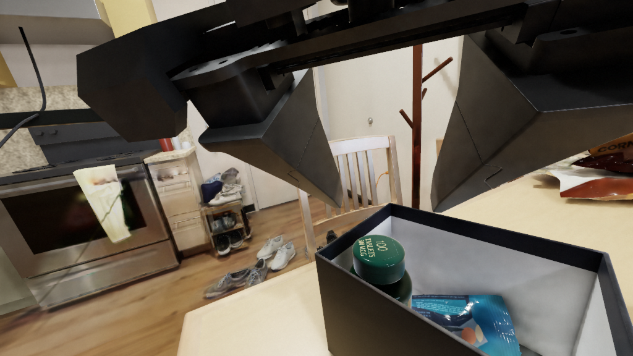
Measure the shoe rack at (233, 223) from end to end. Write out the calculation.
Actual span ≈ 71.2 cm
Edges: (217, 173), (239, 247)
Span in pixels = √((239 - 217)² + (247 - 173)²) = 77 px
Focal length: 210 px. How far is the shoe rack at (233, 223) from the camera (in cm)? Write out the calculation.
Depth = focal length · actual span / span in pixels = 210 · 71.2 / 77 = 194.2 cm
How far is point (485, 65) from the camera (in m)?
0.060
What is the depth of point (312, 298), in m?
0.253
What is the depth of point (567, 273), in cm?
14.6
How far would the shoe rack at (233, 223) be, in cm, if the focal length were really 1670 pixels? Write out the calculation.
Depth = focal length · actual span / span in pixels = 1670 · 71.2 / 77 = 1544.2 cm
